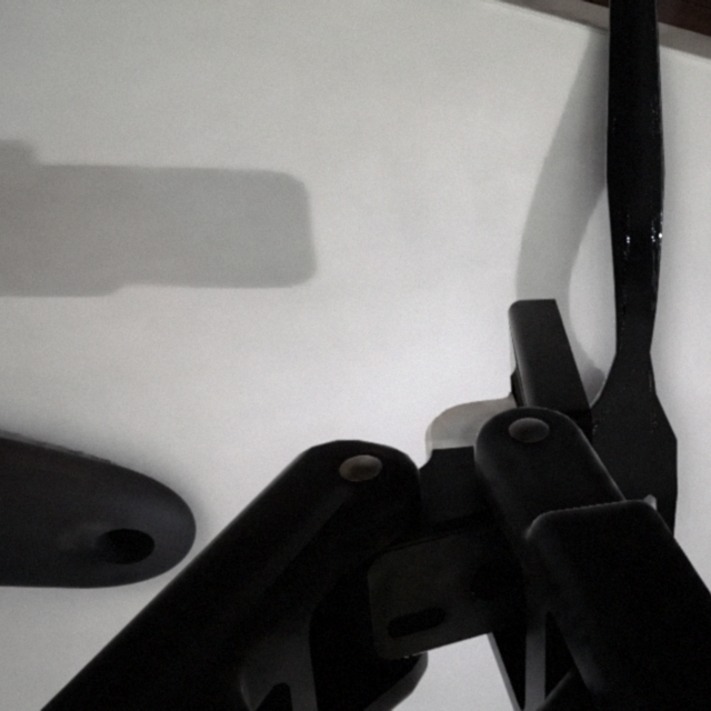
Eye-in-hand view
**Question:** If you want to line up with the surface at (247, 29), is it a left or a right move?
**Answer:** Left

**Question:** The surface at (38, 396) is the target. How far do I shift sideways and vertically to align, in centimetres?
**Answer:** 10.9cm to the left, then 2.8cm down

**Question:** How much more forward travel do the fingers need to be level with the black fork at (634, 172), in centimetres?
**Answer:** 3.9cm

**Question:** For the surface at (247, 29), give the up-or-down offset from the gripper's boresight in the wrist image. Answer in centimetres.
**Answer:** 4.0cm up

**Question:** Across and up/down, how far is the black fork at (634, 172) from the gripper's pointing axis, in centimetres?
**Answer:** 0.2cm to the right, then 1.6cm up

